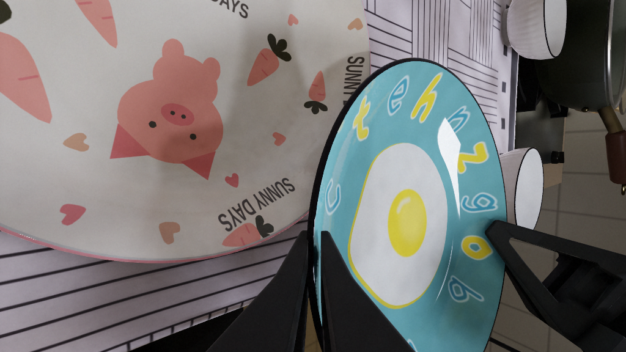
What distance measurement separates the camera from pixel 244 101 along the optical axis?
0.478 feet

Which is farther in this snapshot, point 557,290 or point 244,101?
point 557,290

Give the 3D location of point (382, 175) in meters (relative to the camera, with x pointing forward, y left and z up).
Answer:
(0.161, -0.043, 0.001)

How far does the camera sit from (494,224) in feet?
0.674

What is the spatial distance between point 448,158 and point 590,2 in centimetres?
43.5

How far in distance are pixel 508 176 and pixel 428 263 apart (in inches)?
8.05

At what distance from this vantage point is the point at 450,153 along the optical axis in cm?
20.1

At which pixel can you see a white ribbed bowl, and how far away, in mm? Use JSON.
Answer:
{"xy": [537, 32], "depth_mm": 338}

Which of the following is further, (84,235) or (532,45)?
(532,45)

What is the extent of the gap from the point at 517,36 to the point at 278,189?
0.420 metres

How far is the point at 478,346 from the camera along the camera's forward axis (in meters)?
0.176

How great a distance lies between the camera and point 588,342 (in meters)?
0.163

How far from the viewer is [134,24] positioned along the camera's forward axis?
0.376 ft

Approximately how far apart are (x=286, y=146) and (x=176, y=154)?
0.196ft

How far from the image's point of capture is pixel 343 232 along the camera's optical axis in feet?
0.455

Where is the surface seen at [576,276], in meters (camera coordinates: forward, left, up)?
(0.185, -0.187, -0.071)

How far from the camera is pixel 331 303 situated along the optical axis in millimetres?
61
